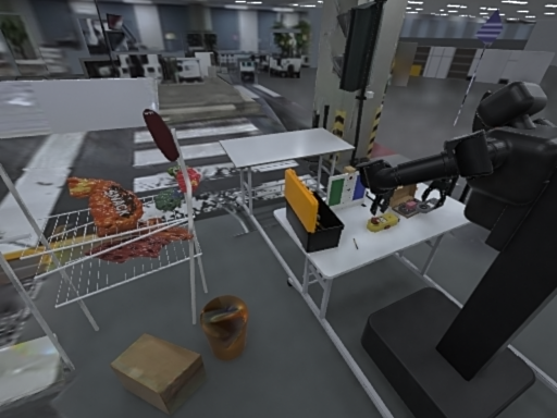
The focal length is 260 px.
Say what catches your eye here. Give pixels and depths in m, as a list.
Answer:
- cover (391, 216): 1.549 m
- brown cardboard box (166, 383): 1.256 m
- toolbox (301, 212): 1.271 m

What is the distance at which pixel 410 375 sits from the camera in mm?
1266

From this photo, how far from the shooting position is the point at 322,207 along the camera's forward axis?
1.494 metres

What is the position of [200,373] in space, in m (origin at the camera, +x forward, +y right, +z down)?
(1.440, -0.423, 0.896)

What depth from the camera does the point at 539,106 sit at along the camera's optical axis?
865 mm

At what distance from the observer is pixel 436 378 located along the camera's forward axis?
1249 millimetres

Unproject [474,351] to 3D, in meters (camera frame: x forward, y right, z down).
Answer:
(1.166, 0.865, 0.625)

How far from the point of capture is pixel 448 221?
159.4cm

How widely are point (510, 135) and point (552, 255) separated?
1.329 feet

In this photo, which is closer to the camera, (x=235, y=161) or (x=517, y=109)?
(x=517, y=109)

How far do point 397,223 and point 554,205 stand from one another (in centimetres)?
76.9

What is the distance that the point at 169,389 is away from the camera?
1.269 m

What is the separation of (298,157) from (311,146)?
0.941 feet

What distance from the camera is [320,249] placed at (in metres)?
1.344

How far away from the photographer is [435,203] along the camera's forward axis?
1.597m

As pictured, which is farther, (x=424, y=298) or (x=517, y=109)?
(x=424, y=298)

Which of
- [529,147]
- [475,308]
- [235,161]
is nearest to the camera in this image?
[529,147]

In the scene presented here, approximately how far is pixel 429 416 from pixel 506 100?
134.7cm
